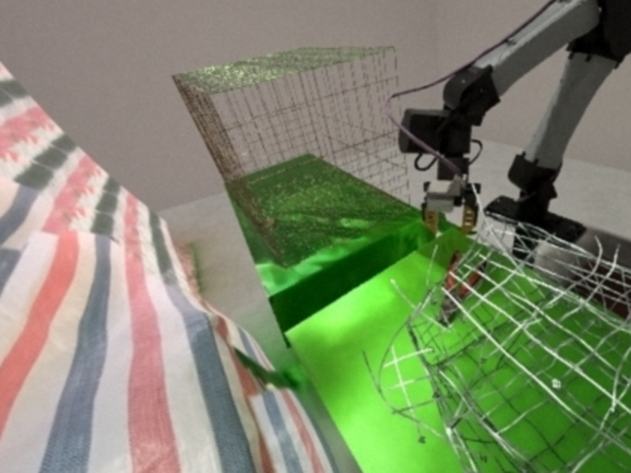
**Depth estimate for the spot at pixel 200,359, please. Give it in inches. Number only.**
31.2

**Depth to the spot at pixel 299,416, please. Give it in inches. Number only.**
30.9

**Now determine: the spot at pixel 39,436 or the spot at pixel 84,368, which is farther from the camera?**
spot at pixel 84,368

